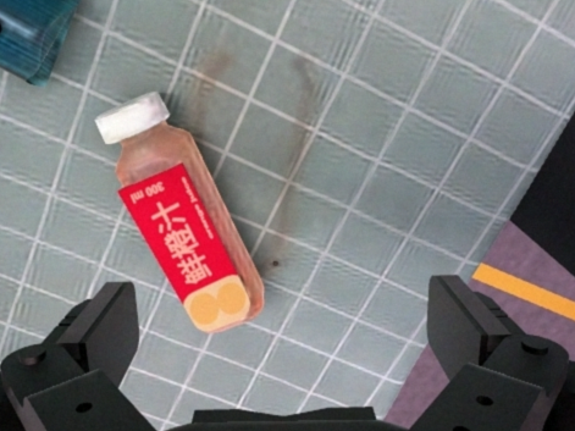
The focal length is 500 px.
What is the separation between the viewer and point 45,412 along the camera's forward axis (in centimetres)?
7.6

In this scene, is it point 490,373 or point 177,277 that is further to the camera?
point 177,277

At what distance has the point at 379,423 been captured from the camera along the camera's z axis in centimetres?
8.3

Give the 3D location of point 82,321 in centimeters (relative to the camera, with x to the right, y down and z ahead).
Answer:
(-4.8, 2.5, 11.7)

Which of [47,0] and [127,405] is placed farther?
[47,0]

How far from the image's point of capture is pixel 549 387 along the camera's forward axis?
0.293 feet

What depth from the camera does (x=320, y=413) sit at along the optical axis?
0.09 metres

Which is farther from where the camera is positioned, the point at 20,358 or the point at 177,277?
the point at 177,277

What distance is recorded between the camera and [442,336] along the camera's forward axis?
135mm

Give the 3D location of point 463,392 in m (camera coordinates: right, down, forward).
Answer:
(0.028, 0.028, 0.080)

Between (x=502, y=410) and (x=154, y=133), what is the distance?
25.1cm

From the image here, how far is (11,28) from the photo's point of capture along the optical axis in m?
0.26

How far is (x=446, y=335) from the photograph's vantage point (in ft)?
0.43

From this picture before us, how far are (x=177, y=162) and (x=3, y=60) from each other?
0.366ft

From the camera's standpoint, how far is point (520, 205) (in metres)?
0.56

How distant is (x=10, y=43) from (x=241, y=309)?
0.20 meters

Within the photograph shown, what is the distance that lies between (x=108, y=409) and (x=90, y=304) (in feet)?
0.18
